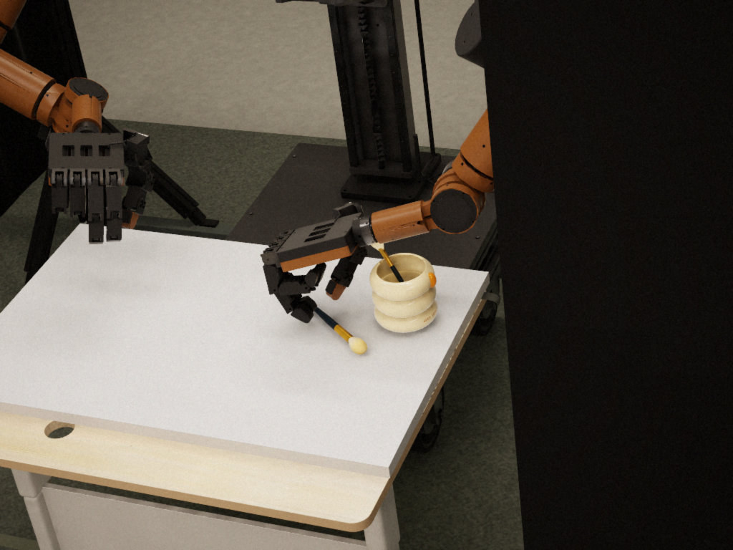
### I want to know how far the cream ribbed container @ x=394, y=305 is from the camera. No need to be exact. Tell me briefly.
The distance between the lens and the cream ribbed container @ x=394, y=305 is 2.5 meters.

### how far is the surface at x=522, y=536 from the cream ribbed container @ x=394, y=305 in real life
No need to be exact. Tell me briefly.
The distance of the cream ribbed container @ x=394, y=305 from the surface at x=522, y=536 is about 0.7 meters.

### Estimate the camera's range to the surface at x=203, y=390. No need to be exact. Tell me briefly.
Measured from the camera, the surface at x=203, y=390 is 2.5 meters away.

